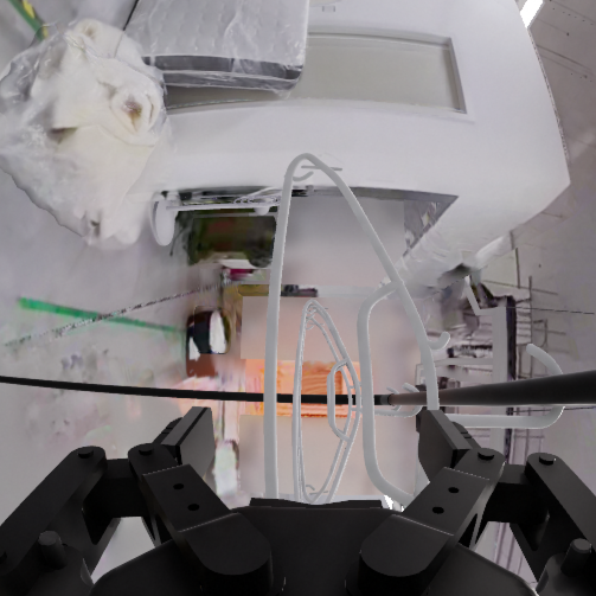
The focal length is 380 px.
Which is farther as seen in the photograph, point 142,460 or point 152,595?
point 142,460

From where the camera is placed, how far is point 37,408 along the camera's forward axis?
4.719ft

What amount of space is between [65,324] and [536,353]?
2.022 meters

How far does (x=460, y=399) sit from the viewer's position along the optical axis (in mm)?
350

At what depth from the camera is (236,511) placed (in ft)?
0.243

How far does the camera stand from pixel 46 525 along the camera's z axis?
0.059 m

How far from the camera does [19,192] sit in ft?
4.352

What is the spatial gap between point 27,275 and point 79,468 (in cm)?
177.4

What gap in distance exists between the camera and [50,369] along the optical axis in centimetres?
157.0

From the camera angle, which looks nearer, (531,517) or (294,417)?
(531,517)

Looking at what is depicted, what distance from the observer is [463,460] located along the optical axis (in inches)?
3.62

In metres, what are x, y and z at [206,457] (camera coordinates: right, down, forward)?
(-0.035, 0.059, 0.131)

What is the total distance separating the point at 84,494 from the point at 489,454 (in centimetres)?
11.1

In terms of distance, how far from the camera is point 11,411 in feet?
4.124

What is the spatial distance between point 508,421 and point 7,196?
5.866 feet

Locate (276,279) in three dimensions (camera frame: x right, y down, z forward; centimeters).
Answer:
(-1.5, -1.3, 26.2)

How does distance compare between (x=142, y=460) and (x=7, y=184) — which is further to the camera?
(x=7, y=184)
